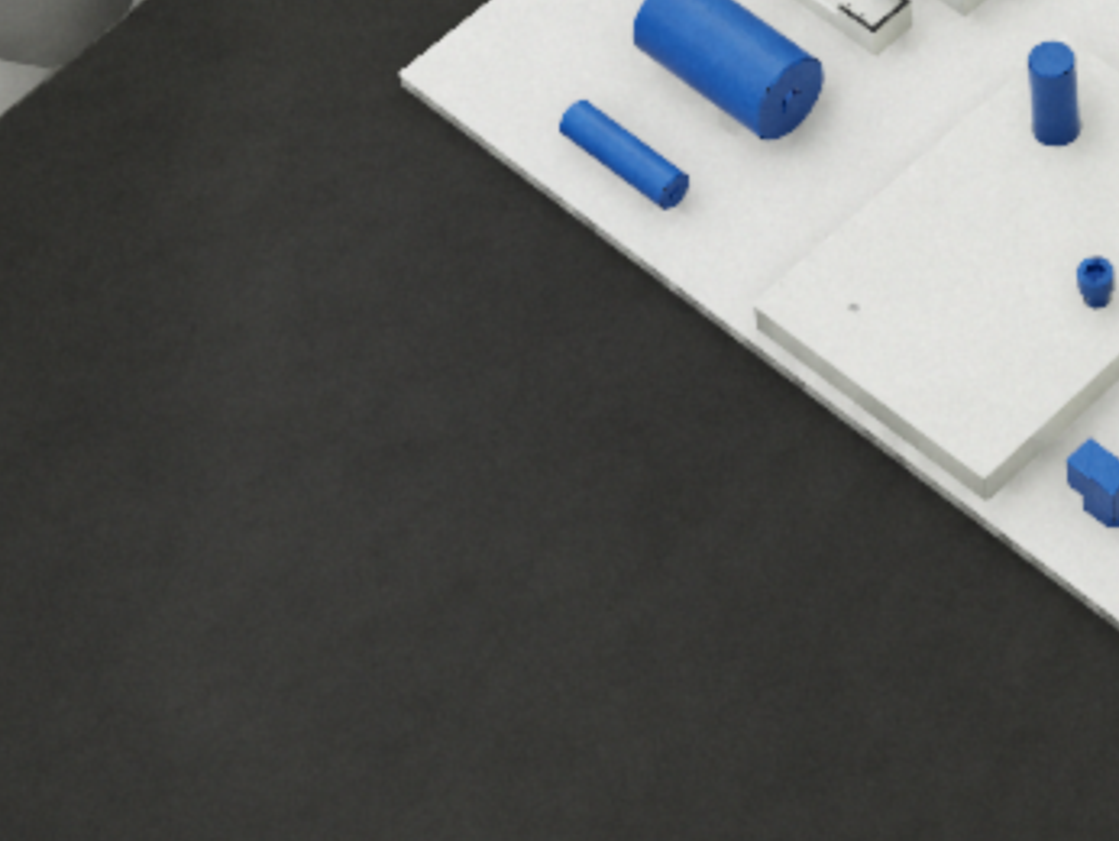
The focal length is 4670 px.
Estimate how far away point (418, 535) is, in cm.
148.1
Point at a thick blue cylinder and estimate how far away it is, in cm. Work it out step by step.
Pixel: (745, 50)
Edge pixels: (699, 93), (756, 14)
Size in pixels = √((756 − 699)² + (93 − 14)²) = 97 px
True size ≈ 3.2 cm
Depth = focal length × true size / size in pixels = 4670 × 3.2 / 97 = 154.1 cm
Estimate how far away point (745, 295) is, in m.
1.529
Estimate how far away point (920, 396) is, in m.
1.486
